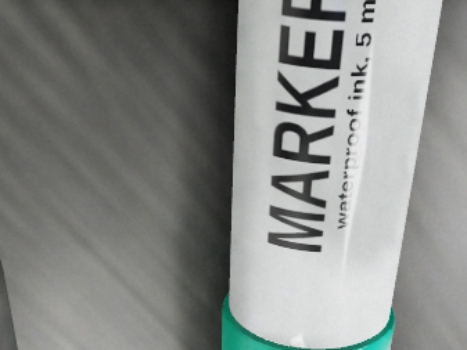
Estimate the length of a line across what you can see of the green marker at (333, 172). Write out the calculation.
Actual size ≈ 2.0 cm
Edges: (233, 169), (412, 175)
Size in pixels = √((412 − 233)² + (175 − 169)²) = 179 px
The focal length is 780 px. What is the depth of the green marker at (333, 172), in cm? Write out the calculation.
Distance = focal length × actual size / size in pixels = 780 × 2.0 / 179 = 8.7 cm
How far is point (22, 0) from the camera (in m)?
0.089
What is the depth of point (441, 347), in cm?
11.8
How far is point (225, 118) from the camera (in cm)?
9.7
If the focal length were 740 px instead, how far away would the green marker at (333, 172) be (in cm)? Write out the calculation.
Distance = focal length × actual size / size in pixels = 740 × 2.0 / 179 = 8.3 cm
